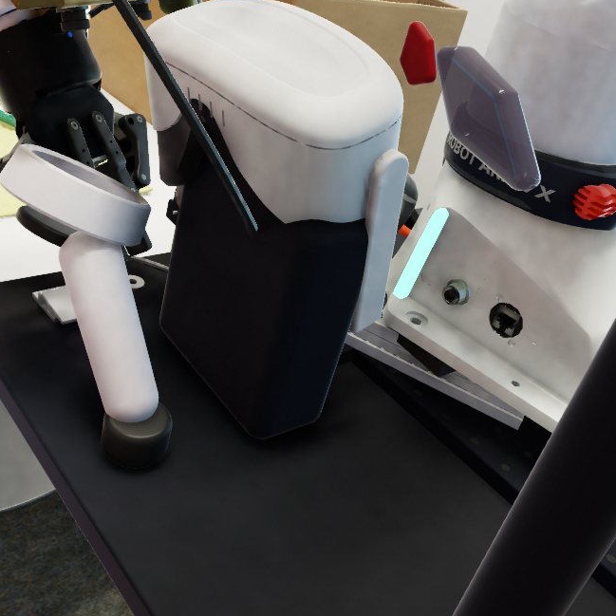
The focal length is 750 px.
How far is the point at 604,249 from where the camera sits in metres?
0.473

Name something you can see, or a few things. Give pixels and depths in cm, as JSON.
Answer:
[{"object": "controller", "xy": [133, 429], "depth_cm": 41.0}]

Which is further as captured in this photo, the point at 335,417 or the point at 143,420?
the point at 335,417

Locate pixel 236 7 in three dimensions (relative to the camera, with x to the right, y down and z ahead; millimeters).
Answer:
(-40, -171, 418)

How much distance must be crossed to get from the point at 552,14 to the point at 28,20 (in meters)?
0.328

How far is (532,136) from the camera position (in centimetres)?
45.9

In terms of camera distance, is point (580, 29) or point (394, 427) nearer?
point (580, 29)

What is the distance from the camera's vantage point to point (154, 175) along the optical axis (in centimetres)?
98.2

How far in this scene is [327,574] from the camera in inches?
15.60

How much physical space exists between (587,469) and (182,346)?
361 mm

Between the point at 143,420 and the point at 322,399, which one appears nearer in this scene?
the point at 143,420

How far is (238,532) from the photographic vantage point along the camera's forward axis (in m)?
0.404

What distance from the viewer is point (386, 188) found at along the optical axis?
0.389 m

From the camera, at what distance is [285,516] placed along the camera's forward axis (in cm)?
42.1

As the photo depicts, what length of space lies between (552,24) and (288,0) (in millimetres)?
505

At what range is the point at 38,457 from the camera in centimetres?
42.9

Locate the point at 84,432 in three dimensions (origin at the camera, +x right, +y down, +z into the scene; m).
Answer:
(-0.129, 0.072, 0.434)

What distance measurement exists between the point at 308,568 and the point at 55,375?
0.640 ft
